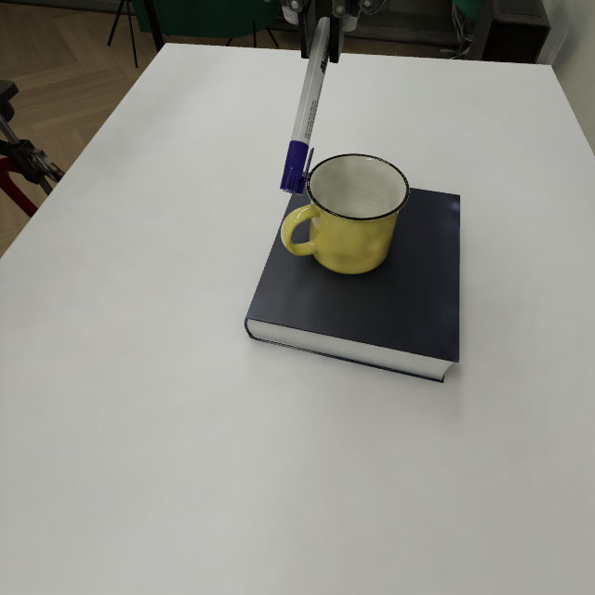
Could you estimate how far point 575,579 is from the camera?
0.969 ft

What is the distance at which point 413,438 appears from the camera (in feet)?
1.169

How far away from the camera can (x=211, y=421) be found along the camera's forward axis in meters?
0.367

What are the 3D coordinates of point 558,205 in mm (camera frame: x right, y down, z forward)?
(362, -127, 533)

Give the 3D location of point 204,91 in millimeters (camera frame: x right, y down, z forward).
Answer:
(-174, -384, 717)

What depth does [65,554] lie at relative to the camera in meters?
0.307

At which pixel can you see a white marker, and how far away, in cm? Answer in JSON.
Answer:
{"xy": [310, 82], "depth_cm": 29.2}

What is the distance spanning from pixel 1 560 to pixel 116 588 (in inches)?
3.86

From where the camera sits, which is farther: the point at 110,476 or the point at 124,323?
the point at 124,323

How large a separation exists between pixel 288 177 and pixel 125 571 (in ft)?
1.091

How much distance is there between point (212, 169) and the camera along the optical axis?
58.5 cm

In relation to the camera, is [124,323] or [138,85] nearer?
[124,323]

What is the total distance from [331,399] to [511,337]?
0.690ft

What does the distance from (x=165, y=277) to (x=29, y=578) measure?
299 mm

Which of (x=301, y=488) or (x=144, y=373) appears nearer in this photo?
(x=301, y=488)

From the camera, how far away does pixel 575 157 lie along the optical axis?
0.595 m

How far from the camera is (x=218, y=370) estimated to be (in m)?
0.397

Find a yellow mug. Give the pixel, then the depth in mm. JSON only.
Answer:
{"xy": [373, 201], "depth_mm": 420}

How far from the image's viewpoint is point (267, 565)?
0.990 feet
